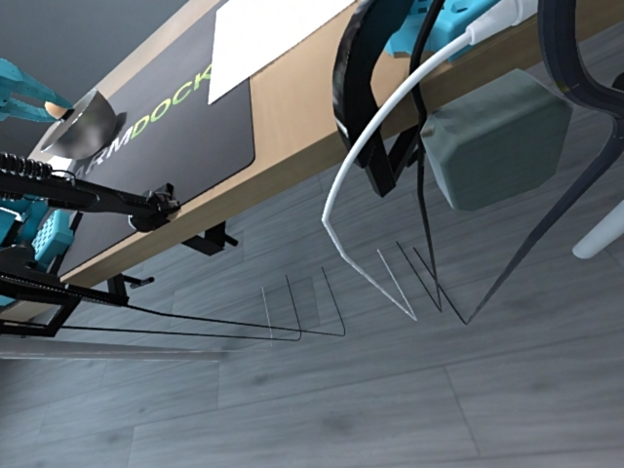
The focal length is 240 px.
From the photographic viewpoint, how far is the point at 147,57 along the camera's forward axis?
1.777ft

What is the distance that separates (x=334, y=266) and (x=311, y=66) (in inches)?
31.35

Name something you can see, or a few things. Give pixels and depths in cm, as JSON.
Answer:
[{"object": "metal bowl", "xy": [85, 140], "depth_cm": 34.1}, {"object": "light orange ball", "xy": [64, 117], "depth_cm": 34.8}]

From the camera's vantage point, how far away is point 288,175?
167 mm

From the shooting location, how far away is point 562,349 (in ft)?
1.881

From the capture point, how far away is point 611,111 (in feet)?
0.217

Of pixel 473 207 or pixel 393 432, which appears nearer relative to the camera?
pixel 473 207

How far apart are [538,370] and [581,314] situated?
17.2 cm

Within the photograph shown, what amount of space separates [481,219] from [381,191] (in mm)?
775

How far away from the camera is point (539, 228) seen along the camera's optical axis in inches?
5.05

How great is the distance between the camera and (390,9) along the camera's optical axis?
113 millimetres

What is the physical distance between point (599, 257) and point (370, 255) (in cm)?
58.3

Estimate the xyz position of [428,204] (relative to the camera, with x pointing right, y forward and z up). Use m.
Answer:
(0.421, 0.876, 0.107)

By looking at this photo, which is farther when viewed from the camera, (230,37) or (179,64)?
(179,64)

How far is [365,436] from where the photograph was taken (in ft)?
2.205

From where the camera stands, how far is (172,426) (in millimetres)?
963

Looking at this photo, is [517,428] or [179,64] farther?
[517,428]

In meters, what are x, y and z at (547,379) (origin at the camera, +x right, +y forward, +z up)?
(0.547, 0.563, -0.339)
